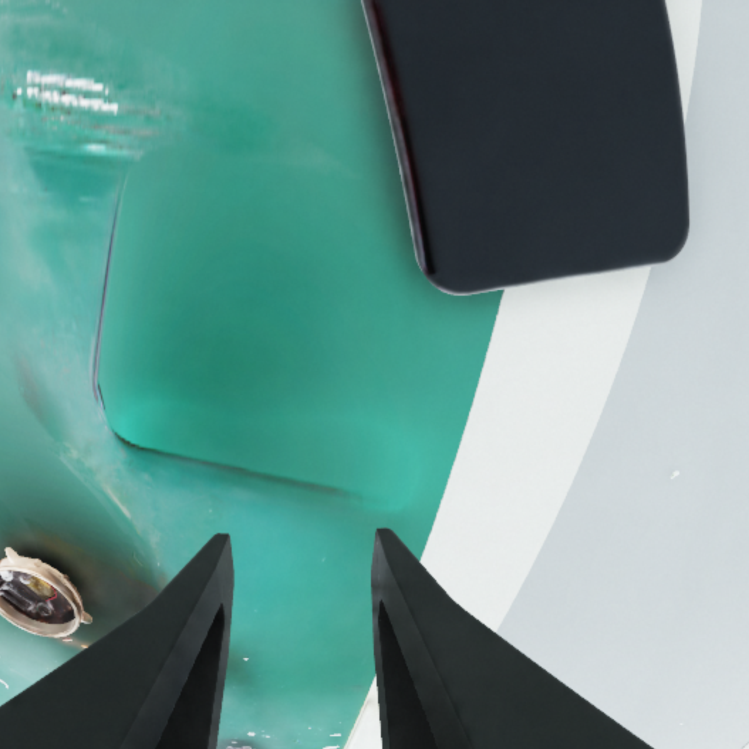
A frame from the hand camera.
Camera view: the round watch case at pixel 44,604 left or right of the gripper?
left

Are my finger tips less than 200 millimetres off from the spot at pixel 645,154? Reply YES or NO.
YES

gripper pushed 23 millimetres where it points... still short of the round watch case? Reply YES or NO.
YES

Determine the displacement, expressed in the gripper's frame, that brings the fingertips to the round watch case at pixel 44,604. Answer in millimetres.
left 111, down 93, forward 54

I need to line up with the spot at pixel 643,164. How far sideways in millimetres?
right 86

